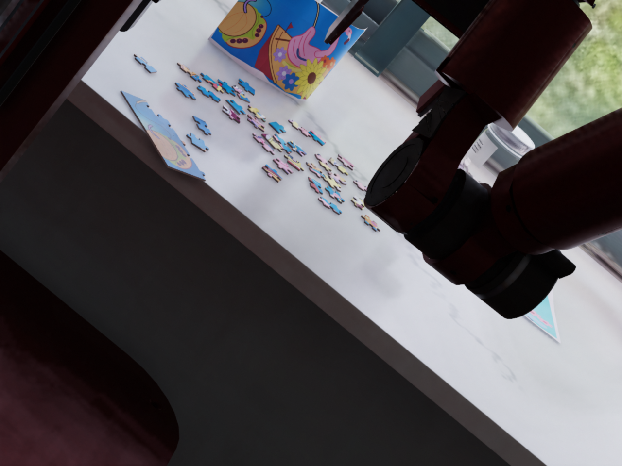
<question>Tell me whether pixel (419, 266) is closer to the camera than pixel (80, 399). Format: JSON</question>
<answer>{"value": false}</answer>
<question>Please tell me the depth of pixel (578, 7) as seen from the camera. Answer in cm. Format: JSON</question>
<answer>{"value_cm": 106.2}</answer>
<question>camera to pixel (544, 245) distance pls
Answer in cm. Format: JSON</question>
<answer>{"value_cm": 103.2}</answer>
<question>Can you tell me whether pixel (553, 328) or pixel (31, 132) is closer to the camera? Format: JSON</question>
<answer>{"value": "pixel (31, 132)"}</answer>
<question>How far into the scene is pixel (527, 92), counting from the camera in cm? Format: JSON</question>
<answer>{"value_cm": 106.8}</answer>
